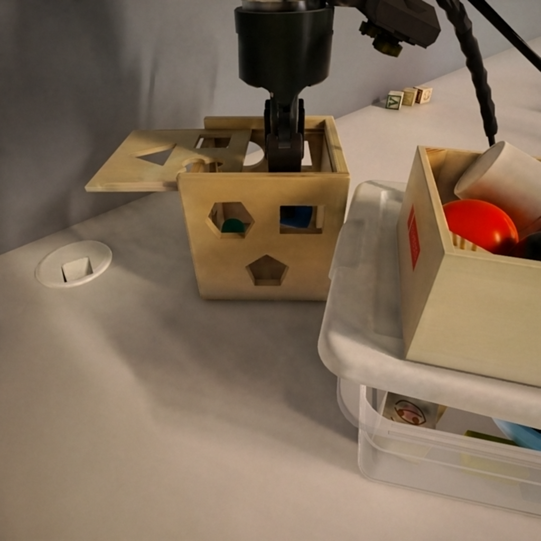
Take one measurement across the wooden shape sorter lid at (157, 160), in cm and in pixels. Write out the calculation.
Actual size ~ 13.3 cm
Opposite edges: (107, 161), (244, 159)
Size in pixels = sqrt((244 - 107)**2 + (161 - 159)**2) = 137 px
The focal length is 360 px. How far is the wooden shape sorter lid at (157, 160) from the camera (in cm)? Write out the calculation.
Depth = focal length * actual size / size in pixels = 360 * 13.3 / 137 = 34.9 cm
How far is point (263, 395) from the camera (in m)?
0.30
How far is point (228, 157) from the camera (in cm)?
34.0
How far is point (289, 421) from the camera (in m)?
0.28
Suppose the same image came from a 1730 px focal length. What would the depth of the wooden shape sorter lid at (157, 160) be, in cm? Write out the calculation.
Depth = focal length * actual size / size in pixels = 1730 * 13.3 / 137 = 167.9 cm
